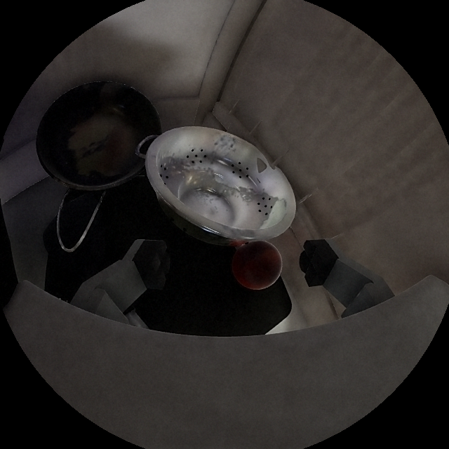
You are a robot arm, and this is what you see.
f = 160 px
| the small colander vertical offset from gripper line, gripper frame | Up by 0.7 in. |
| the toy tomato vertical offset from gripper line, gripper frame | Down by 1.0 in. |
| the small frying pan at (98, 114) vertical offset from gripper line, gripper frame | Up by 3.3 in. |
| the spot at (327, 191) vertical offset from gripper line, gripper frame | Up by 0.8 in. |
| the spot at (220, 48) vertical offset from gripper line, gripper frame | Up by 5.8 in. |
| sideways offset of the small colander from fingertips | Left by 0.6 in. |
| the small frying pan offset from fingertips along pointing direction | 2.0 in. |
